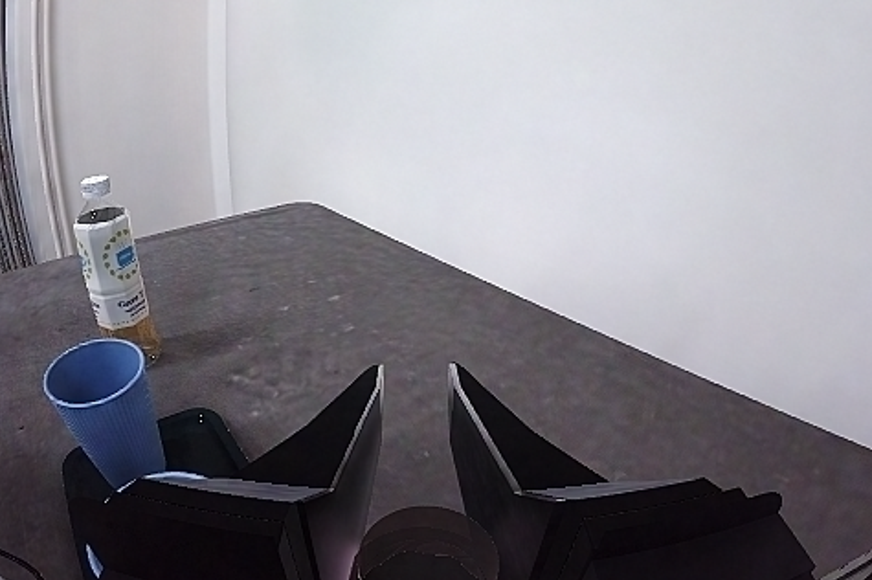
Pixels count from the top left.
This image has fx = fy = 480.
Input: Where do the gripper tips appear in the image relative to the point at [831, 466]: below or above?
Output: above
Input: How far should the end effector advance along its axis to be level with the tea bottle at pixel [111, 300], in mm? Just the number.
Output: 270
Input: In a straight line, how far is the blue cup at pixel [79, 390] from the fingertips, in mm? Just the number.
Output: 330
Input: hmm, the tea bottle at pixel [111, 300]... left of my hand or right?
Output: left
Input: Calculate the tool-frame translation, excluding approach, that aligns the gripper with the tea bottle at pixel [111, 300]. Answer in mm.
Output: left 306, then down 114
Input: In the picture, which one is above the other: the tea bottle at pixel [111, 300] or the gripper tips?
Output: the tea bottle at pixel [111, 300]
